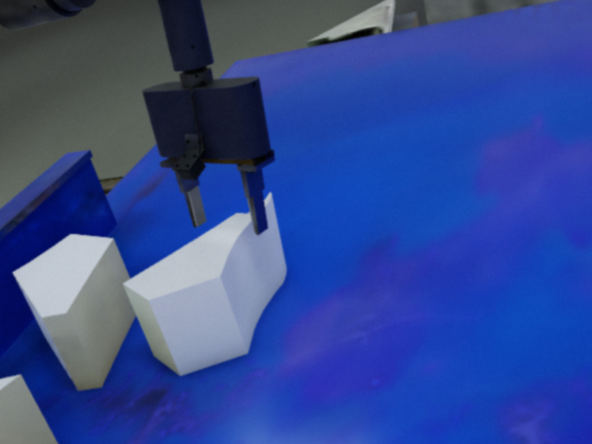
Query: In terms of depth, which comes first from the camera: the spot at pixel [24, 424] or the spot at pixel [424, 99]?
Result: The spot at pixel [24, 424]
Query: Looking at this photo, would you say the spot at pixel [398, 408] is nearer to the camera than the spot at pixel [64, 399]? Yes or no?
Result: Yes
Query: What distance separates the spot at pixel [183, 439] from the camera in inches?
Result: 27.1 inches
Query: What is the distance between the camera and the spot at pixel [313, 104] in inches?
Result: 57.4 inches
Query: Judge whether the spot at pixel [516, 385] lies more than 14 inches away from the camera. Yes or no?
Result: Yes
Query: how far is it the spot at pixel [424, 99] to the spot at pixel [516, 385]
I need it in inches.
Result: 30.7 inches
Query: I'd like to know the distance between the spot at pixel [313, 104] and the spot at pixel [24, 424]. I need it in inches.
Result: 37.9 inches
